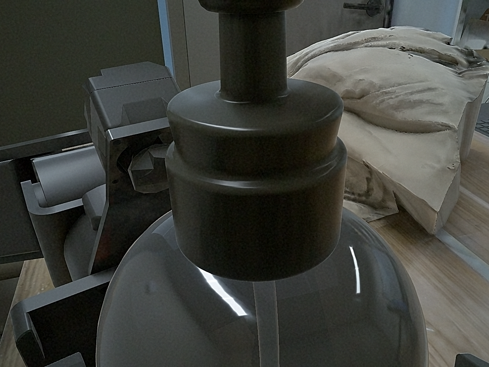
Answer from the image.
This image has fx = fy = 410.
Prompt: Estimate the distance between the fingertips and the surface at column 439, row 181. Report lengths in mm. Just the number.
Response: 374

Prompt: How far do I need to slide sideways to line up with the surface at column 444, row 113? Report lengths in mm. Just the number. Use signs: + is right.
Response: 216

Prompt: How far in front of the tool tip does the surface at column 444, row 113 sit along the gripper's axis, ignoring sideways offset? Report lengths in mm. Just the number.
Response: 358

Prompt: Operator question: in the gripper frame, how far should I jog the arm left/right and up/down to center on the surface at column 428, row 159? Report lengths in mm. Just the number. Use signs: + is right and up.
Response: 193, -38

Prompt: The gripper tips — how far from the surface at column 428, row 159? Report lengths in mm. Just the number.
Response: 385

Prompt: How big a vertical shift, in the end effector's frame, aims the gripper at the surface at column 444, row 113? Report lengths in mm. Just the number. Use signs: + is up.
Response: 6

